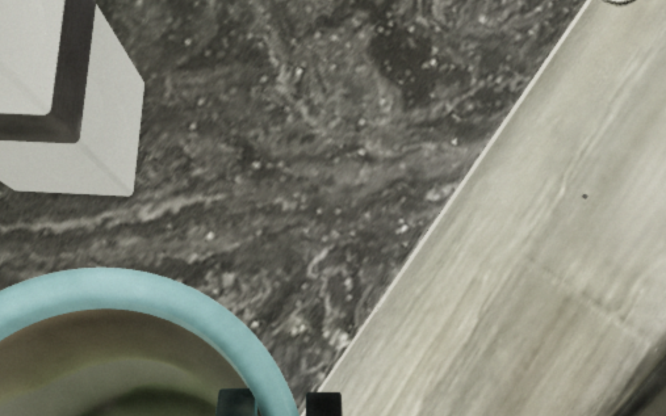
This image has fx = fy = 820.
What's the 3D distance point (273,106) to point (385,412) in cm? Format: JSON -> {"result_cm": 88}
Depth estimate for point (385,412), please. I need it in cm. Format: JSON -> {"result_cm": 112}
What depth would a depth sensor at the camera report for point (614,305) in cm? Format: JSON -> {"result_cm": 115}
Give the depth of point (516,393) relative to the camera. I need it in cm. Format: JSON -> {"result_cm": 113}
